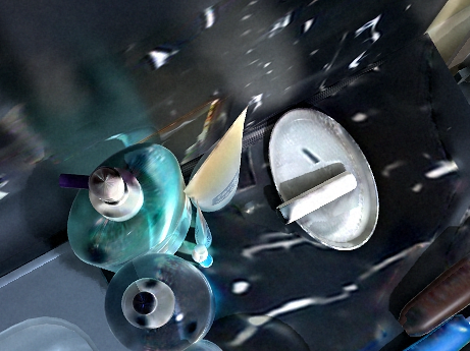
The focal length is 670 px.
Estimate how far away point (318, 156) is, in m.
0.62
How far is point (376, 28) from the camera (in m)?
0.54
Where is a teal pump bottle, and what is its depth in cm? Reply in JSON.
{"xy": [123, 196], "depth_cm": 39.5}
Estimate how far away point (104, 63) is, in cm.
33.6
